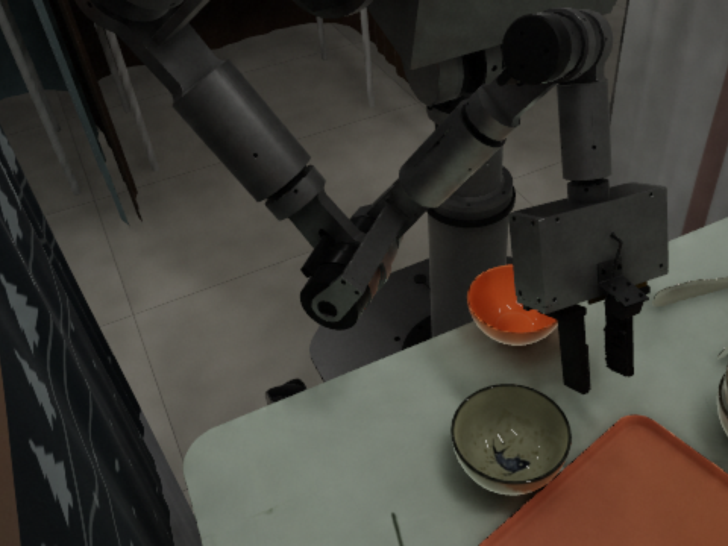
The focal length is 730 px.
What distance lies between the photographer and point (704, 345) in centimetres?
81.6

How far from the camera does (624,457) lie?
2.347ft

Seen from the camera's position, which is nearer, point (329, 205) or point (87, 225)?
point (329, 205)

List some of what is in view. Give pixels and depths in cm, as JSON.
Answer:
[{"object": "grey green bowl", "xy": [484, 436], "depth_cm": 73.8}]

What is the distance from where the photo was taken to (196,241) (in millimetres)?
2229

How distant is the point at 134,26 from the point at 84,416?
1.079 feet

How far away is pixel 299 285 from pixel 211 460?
4.237ft

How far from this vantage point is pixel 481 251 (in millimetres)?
1121

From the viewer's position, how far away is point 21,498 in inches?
15.75

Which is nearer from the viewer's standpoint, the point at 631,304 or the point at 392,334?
the point at 631,304

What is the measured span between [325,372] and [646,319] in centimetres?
69.1

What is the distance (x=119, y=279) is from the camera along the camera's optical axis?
2.129m

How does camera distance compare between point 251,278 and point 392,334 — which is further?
point 251,278

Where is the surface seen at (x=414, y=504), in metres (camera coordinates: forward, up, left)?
(0.704, -0.225, -0.049)

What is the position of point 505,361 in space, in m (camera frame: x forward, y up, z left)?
(0.825, -0.102, -0.163)

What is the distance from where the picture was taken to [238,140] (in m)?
0.645

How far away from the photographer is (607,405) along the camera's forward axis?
0.767 m

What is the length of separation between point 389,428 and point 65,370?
32.6 cm
